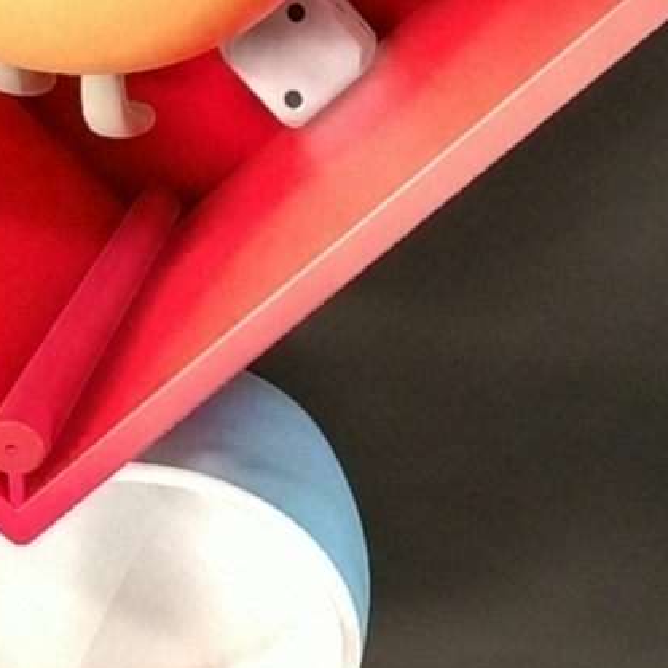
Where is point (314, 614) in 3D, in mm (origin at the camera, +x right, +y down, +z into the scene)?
(-3, 45, 204)

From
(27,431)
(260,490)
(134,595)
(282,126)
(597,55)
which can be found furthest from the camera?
(134,595)

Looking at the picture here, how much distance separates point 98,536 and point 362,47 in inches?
3.81

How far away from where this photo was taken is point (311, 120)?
18.0 cm

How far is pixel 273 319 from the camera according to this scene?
0.12 m

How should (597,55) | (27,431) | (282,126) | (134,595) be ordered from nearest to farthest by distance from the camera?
1. (597,55)
2. (27,431)
3. (282,126)
4. (134,595)

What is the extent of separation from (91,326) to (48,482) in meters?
0.03

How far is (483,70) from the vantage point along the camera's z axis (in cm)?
12.7

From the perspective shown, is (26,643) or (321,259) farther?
(26,643)

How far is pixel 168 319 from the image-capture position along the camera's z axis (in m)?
0.15

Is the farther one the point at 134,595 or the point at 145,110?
the point at 134,595

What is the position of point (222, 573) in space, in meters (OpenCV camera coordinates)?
(-0.019, 0.042, 0.221)

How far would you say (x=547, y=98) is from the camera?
0.11 m

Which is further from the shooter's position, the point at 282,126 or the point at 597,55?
the point at 282,126

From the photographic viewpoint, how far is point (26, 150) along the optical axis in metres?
0.19

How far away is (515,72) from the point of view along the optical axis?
11.7 centimetres

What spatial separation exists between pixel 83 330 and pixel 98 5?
0.04 m

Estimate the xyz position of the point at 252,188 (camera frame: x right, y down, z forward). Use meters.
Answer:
(-0.011, -0.020, 0.175)

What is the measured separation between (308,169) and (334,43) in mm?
25

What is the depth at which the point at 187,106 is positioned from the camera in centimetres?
19.5

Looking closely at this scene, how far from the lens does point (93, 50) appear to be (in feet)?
0.46

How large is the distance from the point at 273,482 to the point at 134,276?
34 millimetres
